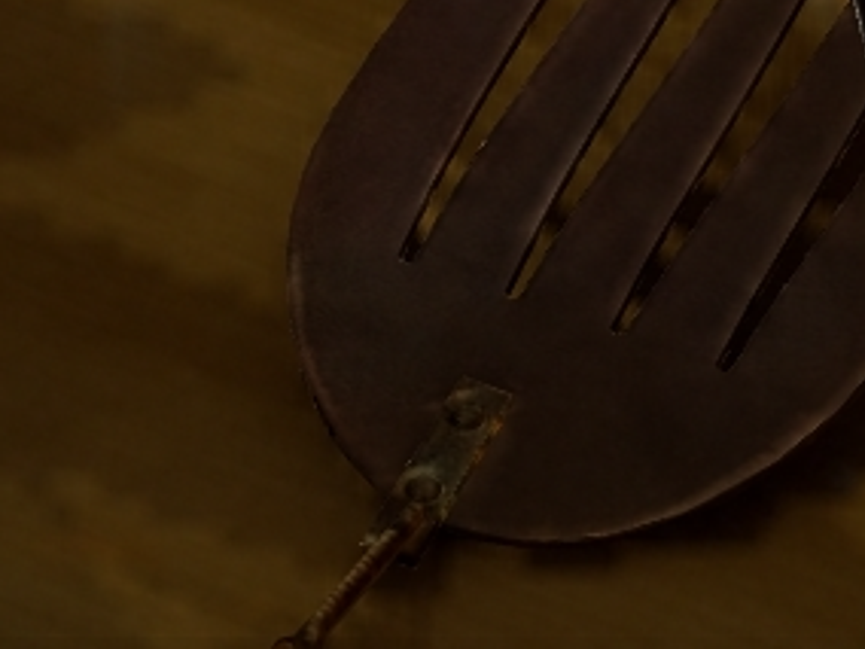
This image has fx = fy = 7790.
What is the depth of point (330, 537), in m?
0.818
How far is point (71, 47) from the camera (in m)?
0.904
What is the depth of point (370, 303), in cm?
83.3
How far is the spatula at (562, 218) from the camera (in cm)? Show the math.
Real size ≈ 6.3 cm
Edges: (286, 287), (849, 148)
Size in the image = √((849 - 286)² + (287 - 148)²) = 580 px
Depth = focal length × real size / size in the image = 7790 × 6.3 / 580 = 84.6 cm
